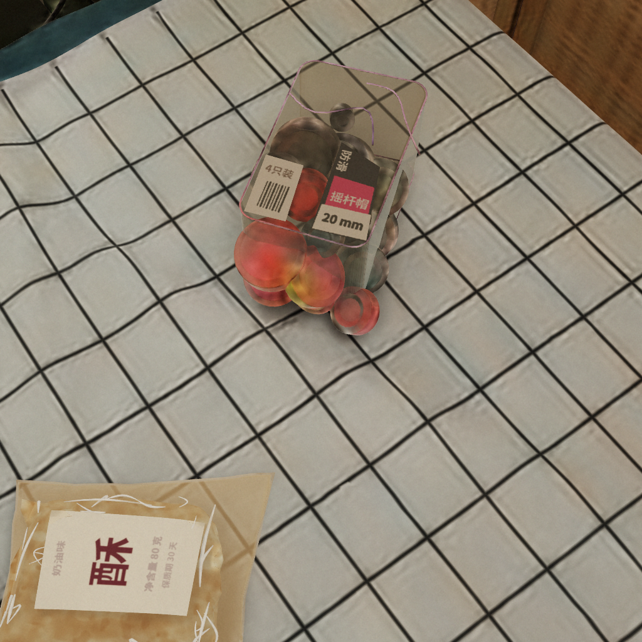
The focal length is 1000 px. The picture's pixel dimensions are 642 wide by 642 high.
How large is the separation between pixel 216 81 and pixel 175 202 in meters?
0.09

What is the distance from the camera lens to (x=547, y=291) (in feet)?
1.88

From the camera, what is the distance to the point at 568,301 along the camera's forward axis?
569 mm

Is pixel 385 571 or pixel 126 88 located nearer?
pixel 385 571

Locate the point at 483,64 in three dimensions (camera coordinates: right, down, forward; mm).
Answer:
(105, -166, 648)

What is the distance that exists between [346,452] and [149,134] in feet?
0.79

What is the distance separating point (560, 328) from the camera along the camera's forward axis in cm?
56.1

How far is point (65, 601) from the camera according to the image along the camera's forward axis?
45.4cm

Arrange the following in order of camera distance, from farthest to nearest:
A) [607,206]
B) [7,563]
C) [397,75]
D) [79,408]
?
[397,75], [607,206], [79,408], [7,563]

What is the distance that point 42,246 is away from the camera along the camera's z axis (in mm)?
566

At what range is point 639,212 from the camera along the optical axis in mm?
597

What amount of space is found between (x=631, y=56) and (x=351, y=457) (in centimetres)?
67.6

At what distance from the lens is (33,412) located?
0.53 metres

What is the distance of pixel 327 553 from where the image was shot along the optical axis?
50.1 cm

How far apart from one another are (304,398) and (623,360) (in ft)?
0.58

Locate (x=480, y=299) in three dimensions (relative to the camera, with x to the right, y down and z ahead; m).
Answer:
(0.091, -0.012, 0.569)

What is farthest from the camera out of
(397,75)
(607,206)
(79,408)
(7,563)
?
(397,75)

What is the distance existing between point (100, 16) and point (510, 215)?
0.30 metres

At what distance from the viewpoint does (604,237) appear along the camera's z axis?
590 mm

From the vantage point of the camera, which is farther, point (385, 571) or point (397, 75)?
point (397, 75)

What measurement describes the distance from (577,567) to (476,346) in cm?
12.9

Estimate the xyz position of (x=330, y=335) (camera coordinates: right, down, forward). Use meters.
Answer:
(0.005, 0.008, 0.554)

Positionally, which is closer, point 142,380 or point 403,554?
point 403,554
